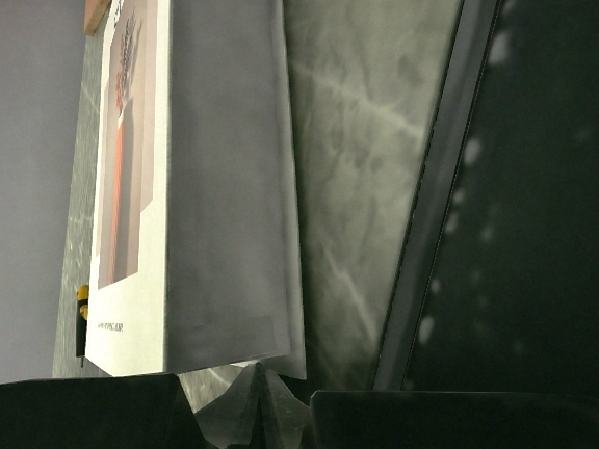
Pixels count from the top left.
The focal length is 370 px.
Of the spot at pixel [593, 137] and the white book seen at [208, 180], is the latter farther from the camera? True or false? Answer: true
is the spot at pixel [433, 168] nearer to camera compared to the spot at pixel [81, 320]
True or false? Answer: true
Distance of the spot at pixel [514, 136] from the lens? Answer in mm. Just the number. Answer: 76
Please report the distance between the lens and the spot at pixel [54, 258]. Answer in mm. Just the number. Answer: 650
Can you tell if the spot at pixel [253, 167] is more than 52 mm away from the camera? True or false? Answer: true
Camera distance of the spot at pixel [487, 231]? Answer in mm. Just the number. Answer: 78
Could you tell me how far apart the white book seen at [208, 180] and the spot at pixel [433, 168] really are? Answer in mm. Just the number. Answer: 63
